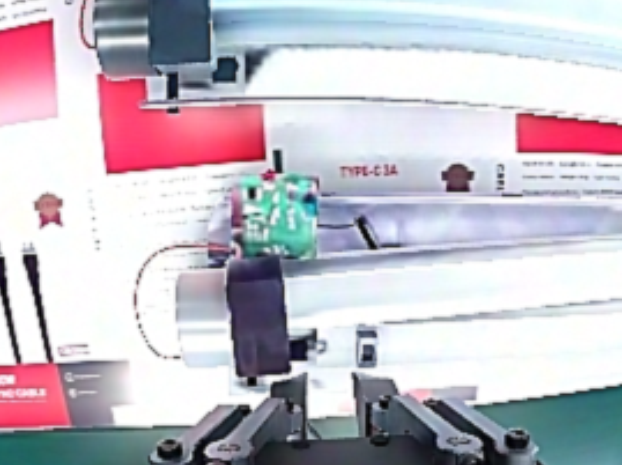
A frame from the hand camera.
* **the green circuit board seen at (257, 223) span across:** 0.04 metres
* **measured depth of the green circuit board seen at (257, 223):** 0.27 metres
